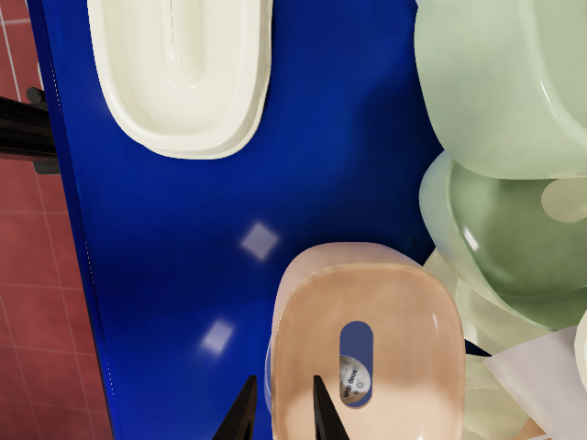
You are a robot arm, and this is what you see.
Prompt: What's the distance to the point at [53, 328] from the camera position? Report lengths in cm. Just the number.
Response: 92.5

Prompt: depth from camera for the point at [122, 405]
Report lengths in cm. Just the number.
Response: 17.1

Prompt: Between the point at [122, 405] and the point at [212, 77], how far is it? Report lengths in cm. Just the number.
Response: 27.3

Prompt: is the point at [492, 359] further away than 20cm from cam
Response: no

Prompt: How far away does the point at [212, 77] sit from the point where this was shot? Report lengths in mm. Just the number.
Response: 114

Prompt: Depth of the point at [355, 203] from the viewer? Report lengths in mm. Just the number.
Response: 121

